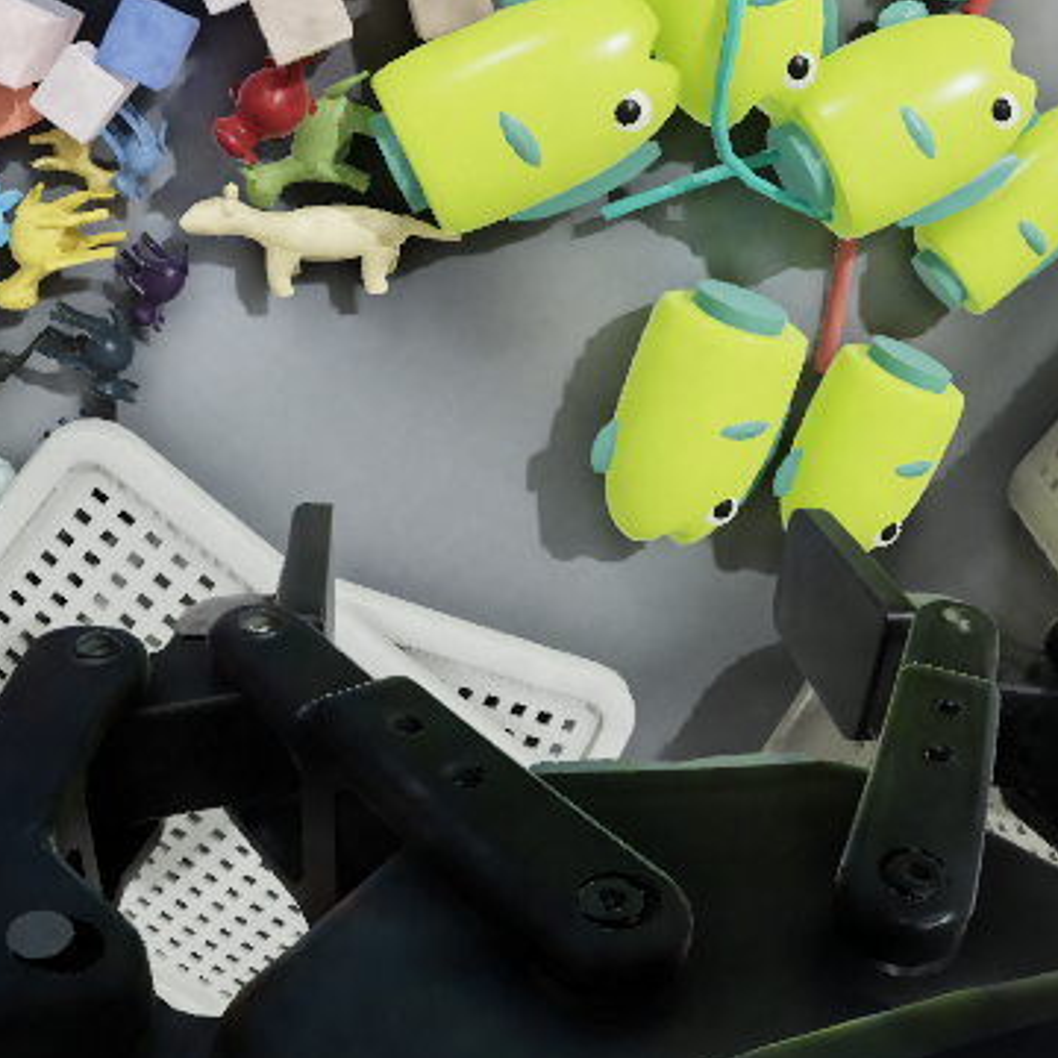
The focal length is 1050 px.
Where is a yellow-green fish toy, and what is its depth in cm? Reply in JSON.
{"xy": [692, 383], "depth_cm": 27.1}
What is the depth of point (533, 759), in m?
0.328
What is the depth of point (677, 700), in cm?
36.7
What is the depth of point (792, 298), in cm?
29.9
